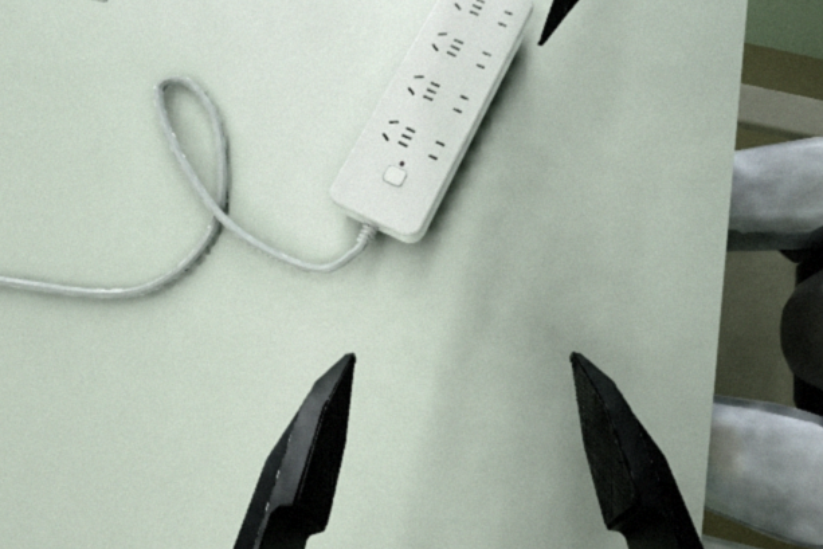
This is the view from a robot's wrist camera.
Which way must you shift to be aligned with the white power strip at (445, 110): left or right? Left, as far as I can tell.
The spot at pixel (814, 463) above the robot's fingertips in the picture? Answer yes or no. No.
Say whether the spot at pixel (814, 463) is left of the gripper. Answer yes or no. no
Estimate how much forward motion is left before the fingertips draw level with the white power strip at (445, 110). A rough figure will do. 18 cm forward.
